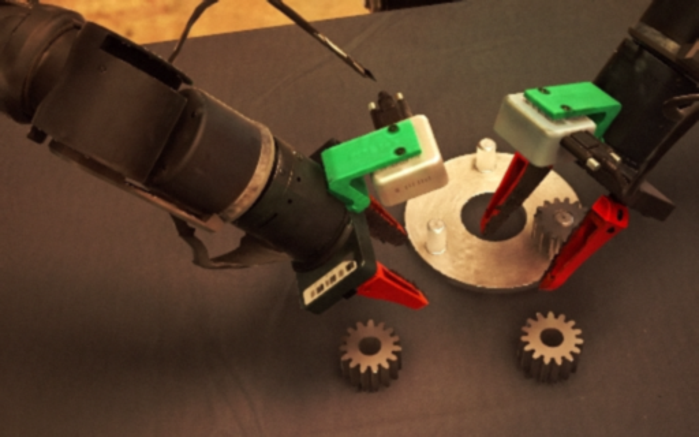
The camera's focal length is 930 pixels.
Measured from the camera, the farther of the point at [168, 142] and the gear seen at [546, 350] is the gear seen at [546, 350].
Measured from the camera, the farther of the point at [32, 145] and the point at [153, 17] is the point at [153, 17].
Measured from the camera, the farther of the point at [625, 79] and the point at [47, 67] is the point at [625, 79].
Measured from the camera, the farther of the point at [357, 141] and the point at [526, 258] is the point at [526, 258].
The gear seen at [546, 350] and the point at [32, 145] sit about 18.8 in from each other.
